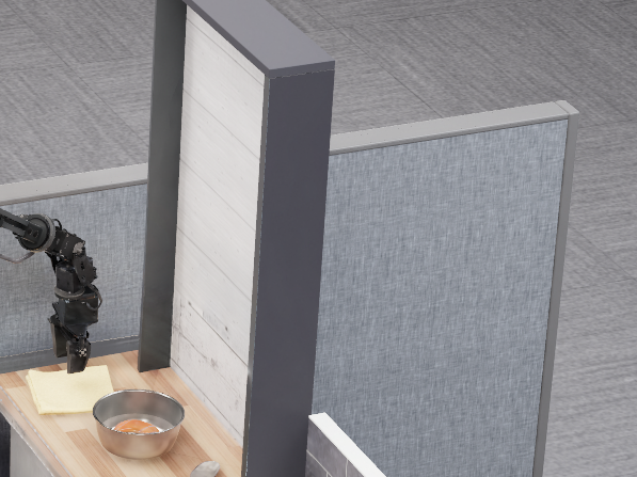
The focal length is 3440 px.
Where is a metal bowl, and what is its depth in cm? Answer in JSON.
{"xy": [158, 406], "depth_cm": 437.6}
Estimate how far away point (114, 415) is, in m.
4.377
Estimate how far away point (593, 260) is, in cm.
619.8
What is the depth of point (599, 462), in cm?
554.7
